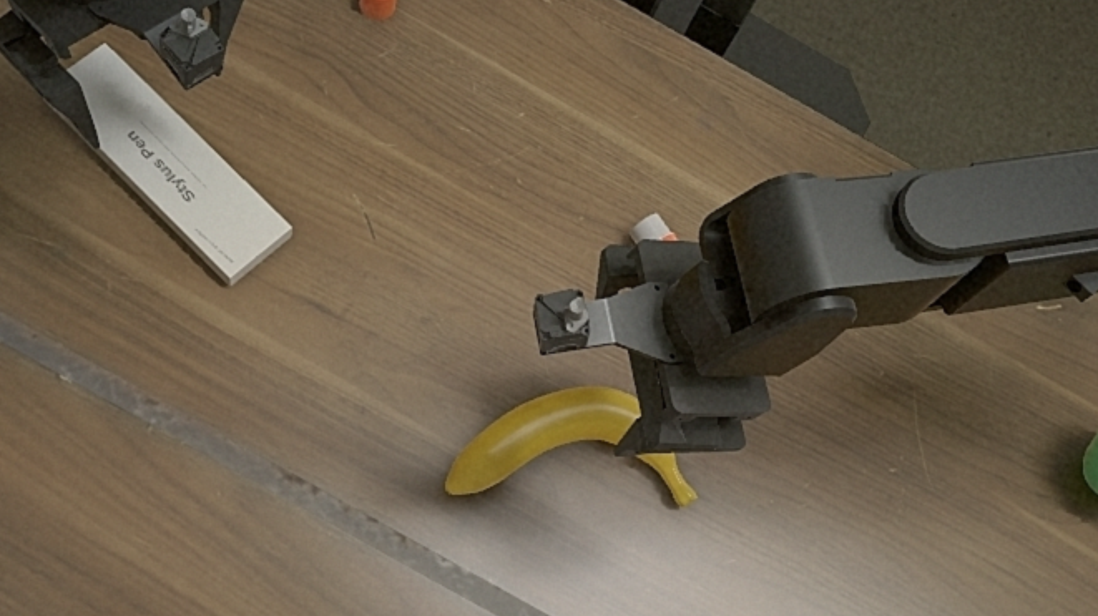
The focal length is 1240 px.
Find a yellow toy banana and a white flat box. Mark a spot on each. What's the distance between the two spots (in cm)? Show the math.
Yellow toy banana: at (509, 440), depth ~ 81.3 cm
White flat box: at (195, 200), depth ~ 85.2 cm
Difference in the image plane ~ 27.0 cm
Depth difference = 85.2 - 81.3 = 3.9 cm
Distance = sqrt(difference in the image plane**2 + depth difference**2) = sqrt(27.0**2 + 3.9**2) = 27.3 cm
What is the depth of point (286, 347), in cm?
84.5
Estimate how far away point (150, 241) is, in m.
0.854
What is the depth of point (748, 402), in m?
0.672
